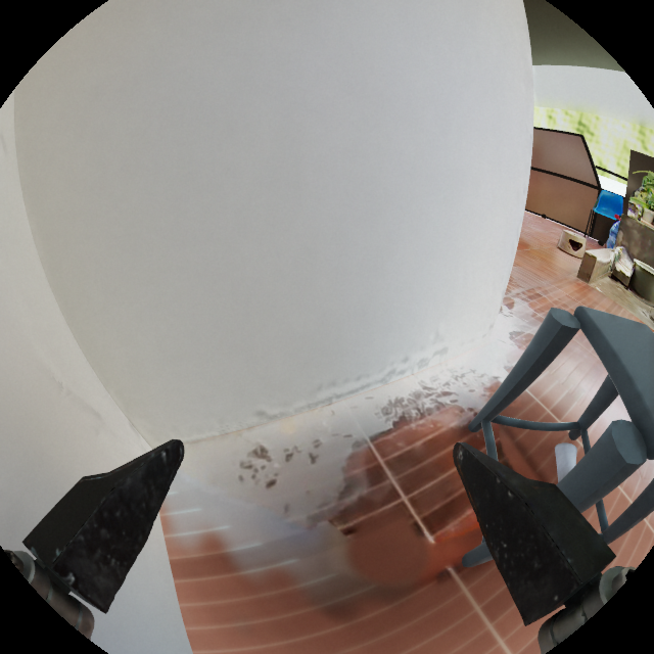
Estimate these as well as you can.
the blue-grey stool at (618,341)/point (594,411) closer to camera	The blue-grey stool at (618,341)
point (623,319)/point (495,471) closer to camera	Point (495,471)
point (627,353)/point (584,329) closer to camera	Point (627,353)
